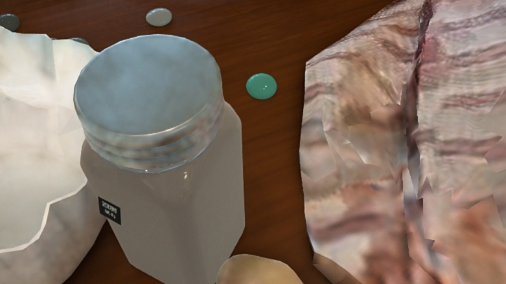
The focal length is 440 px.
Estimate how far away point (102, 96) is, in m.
0.13
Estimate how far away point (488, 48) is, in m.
0.23
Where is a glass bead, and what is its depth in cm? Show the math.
Position in the image: (162, 13)
Edges: (145, 17), (171, 17)
Size in pixels = 171 - 145 = 26 px
Actual size ≈ 1.9 cm
Distance = focal length · actual size / size in pixels = 440 · 1.9 / 26 = 32.2 cm
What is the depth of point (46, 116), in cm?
24.2
